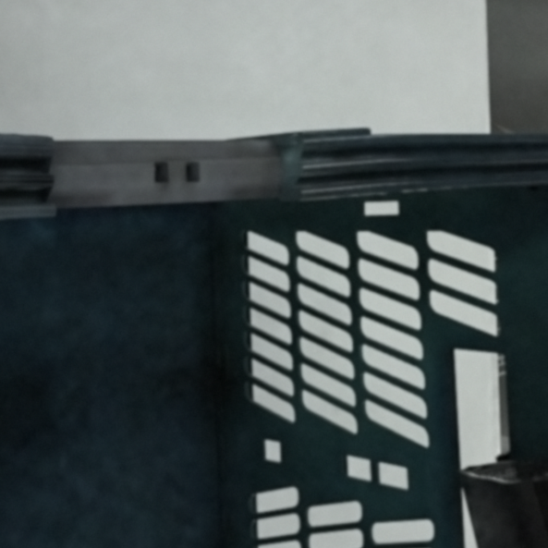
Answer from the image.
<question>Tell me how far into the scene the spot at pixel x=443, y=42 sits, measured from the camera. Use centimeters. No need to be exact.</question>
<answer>The camera sees the spot at pixel x=443, y=42 at a depth of 65cm.</answer>
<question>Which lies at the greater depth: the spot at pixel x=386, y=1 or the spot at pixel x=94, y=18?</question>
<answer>Between the spot at pixel x=386, y=1 and the spot at pixel x=94, y=18, the more distant from the lens is the spot at pixel x=386, y=1.</answer>
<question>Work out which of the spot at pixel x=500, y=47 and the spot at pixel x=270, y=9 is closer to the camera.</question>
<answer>Between the spot at pixel x=500, y=47 and the spot at pixel x=270, y=9, the one more in the foreground is the spot at pixel x=270, y=9.</answer>
